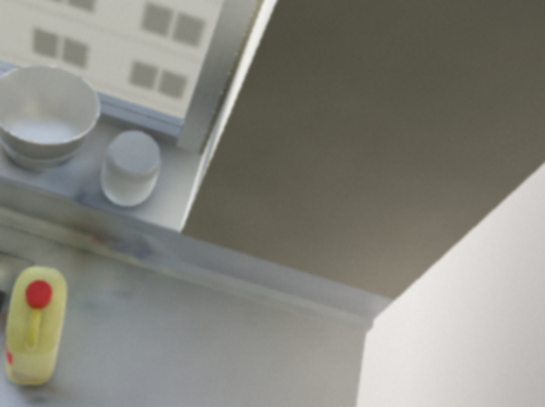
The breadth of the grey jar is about 0.3 ft.
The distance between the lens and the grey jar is 5.0 ft.
